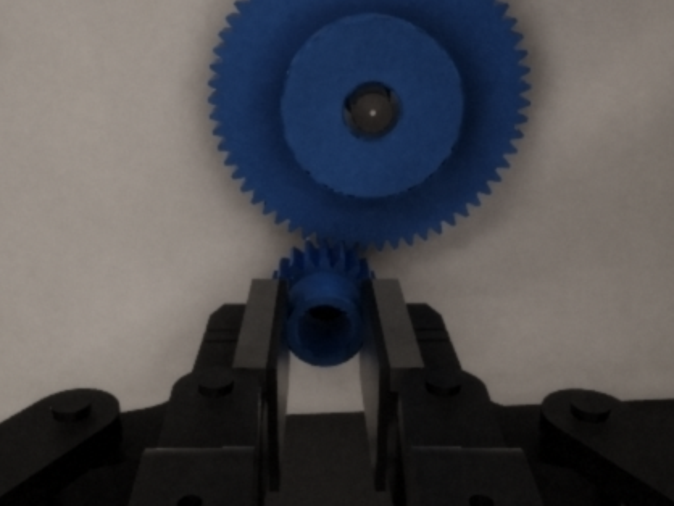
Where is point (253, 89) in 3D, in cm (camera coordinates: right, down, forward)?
(-1.6, -3.2, 14.9)

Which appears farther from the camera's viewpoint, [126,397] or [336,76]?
[126,397]

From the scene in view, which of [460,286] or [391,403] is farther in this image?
[460,286]

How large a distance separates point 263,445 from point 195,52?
85 mm

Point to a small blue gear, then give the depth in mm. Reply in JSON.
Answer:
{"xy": [313, 287], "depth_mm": 145}

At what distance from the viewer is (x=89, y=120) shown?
16.1 centimetres

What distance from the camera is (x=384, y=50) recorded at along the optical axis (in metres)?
0.137

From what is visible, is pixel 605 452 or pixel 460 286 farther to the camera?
pixel 460 286

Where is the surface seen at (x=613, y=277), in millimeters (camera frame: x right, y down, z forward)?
(62, 6, 176)

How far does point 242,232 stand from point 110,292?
34 mm

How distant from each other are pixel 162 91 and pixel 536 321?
3.85 inches

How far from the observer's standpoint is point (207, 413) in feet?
0.326

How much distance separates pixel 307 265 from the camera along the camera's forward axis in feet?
0.495

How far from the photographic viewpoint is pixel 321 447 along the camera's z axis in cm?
19.9

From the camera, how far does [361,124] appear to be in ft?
0.469

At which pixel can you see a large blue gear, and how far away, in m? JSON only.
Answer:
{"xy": [444, 31], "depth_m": 0.146}

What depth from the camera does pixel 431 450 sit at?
8.5 centimetres

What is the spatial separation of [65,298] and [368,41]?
0.091 meters

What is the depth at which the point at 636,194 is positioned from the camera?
0.169m
